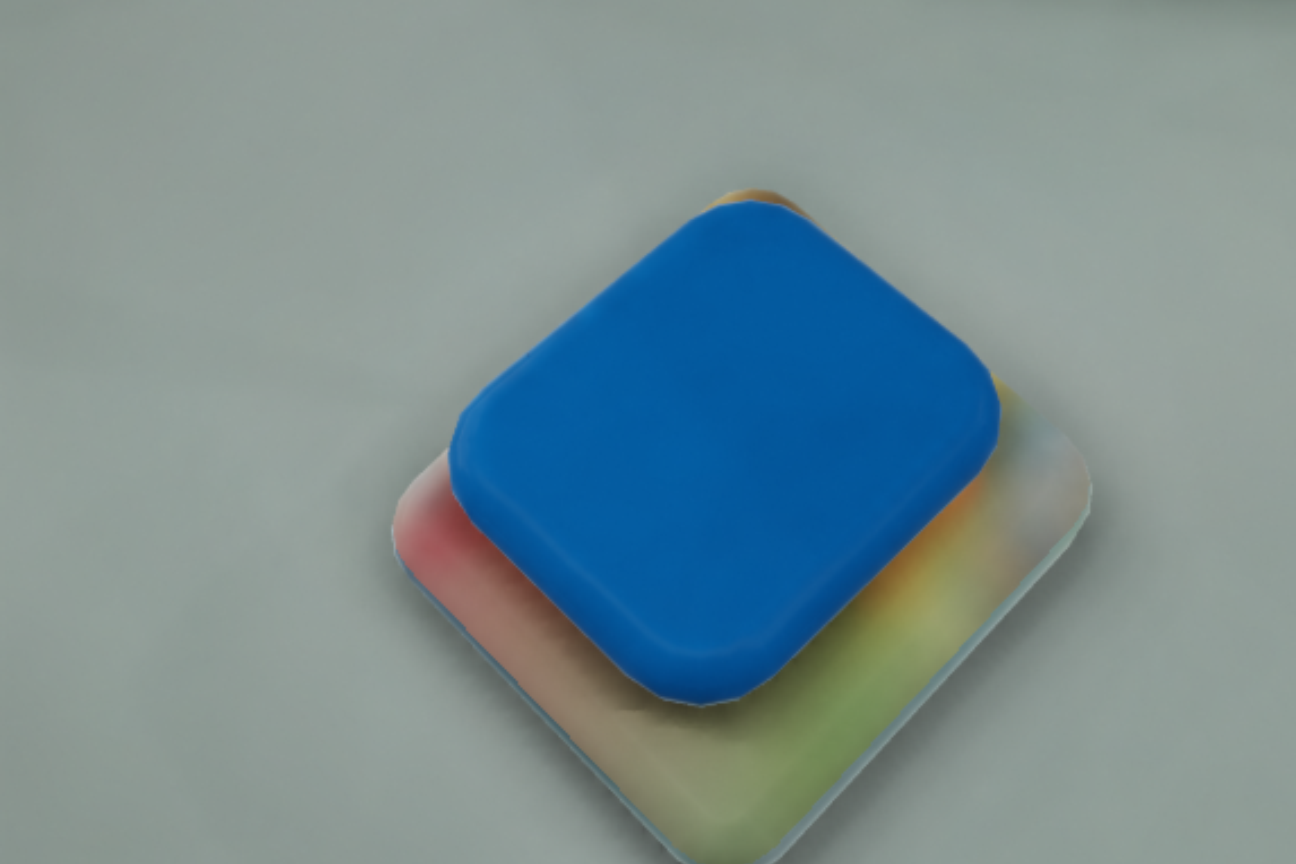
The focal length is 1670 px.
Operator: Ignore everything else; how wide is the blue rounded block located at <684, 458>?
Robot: roughly 10.7 cm
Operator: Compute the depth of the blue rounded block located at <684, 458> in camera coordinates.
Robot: roughly 33.2 cm
